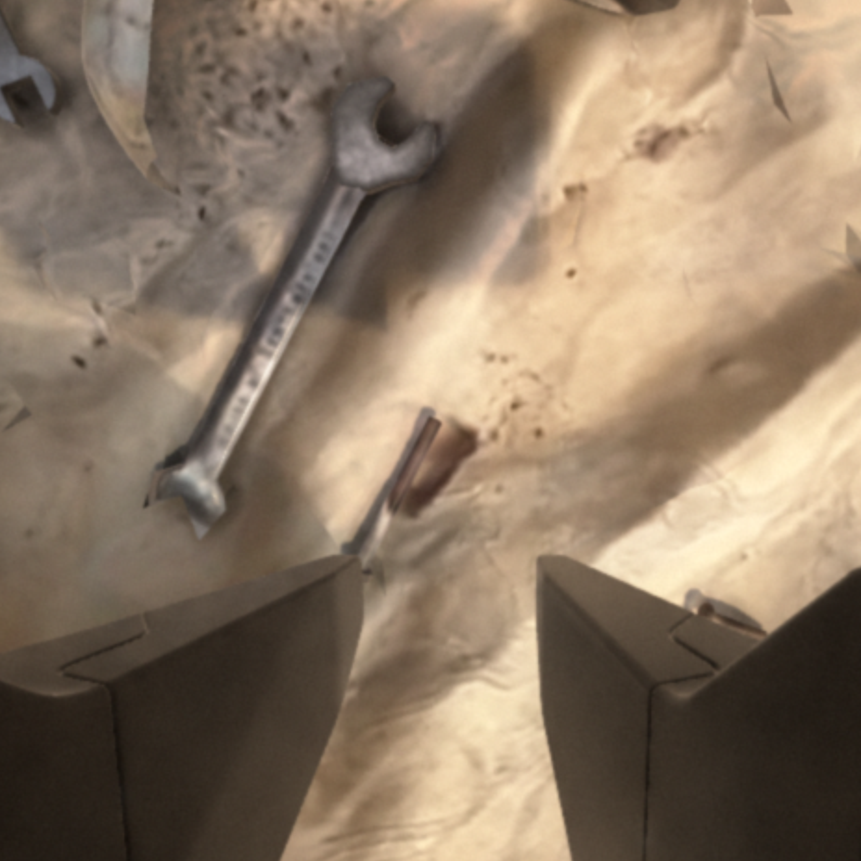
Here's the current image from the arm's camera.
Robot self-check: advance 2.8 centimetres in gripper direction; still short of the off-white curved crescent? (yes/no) yes
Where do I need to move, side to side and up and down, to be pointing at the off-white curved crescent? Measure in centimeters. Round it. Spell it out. eight centimetres left and nine centimetres up
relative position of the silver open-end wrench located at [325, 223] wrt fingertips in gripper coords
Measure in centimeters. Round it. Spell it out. four centimetres left, six centimetres up and eight centimetres forward
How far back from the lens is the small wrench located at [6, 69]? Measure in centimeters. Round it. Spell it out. sixteen centimetres
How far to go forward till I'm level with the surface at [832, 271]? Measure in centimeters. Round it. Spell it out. eight centimetres
